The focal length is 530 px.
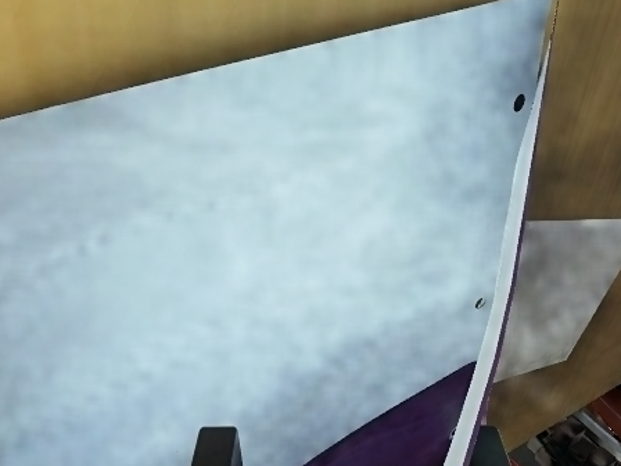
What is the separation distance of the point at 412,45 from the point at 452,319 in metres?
0.149

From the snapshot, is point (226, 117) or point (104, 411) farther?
point (104, 411)

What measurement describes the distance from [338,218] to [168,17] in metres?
0.087

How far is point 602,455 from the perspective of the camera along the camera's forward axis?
1.382 ft

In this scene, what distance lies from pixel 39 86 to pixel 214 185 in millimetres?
50

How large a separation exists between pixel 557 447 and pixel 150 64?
0.460 meters

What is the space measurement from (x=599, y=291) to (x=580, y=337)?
1.68 inches

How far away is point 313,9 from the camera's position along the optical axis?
0.492 feet

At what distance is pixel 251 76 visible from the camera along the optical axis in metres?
0.139

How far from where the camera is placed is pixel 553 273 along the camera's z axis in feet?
0.994

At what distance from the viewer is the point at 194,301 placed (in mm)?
170

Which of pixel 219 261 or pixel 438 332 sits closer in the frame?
pixel 219 261

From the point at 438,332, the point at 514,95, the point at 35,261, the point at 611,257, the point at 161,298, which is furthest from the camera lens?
the point at 611,257

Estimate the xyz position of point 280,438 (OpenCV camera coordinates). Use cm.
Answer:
(-1.3, 8.9, 22.9)

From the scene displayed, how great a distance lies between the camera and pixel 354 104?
0.164m

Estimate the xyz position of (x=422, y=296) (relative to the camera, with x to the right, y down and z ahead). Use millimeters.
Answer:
(50, 28, 239)

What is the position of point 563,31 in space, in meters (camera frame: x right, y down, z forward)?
(0.102, -0.081, 0.211)

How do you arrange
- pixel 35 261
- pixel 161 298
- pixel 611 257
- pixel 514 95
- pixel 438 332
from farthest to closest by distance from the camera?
pixel 611 257, pixel 438 332, pixel 514 95, pixel 161 298, pixel 35 261

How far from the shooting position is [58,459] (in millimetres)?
164

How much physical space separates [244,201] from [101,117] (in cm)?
5.2

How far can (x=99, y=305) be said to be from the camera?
0.494ft

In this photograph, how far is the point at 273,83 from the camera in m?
0.144

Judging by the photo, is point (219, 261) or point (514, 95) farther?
point (514, 95)
